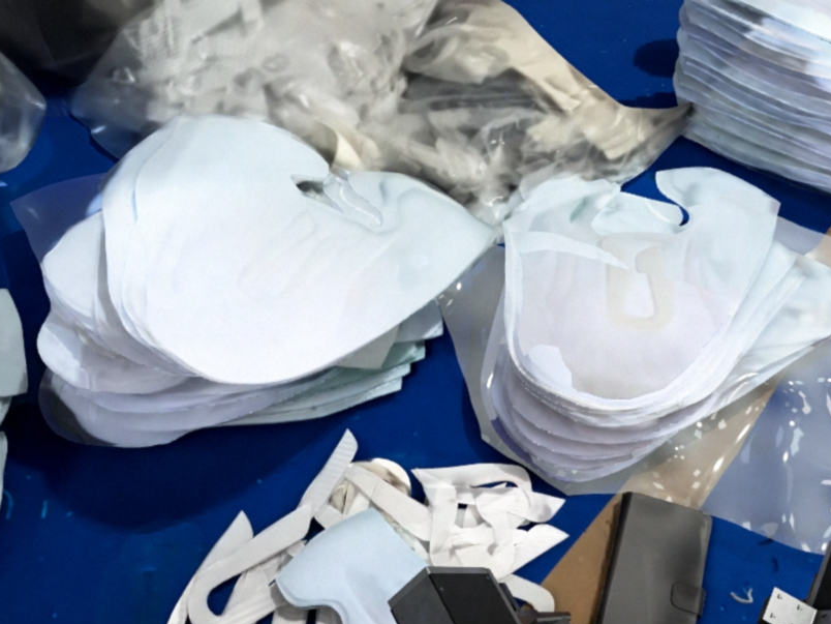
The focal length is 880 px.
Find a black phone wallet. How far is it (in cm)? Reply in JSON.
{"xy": [664, 577], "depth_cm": 76.8}
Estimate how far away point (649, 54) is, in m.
1.20
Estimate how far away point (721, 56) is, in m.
0.99
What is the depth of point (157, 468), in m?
0.84
